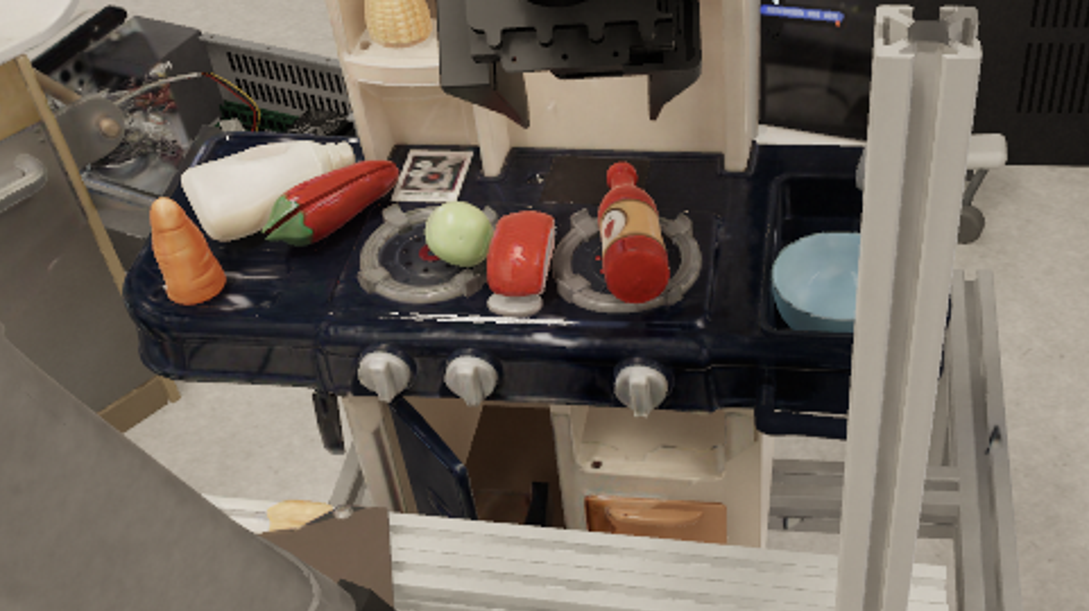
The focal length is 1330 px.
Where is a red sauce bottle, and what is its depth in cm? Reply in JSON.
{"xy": [621, 234], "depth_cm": 67.0}
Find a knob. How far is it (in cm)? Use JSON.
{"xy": [641, 390], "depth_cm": 66.5}
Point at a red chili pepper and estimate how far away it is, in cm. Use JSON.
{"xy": [333, 211], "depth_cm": 72.5}
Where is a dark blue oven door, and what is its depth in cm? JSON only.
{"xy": [424, 460], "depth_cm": 71.7}
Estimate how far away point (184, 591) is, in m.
0.347
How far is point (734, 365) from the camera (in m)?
0.676
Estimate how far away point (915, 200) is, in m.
0.279
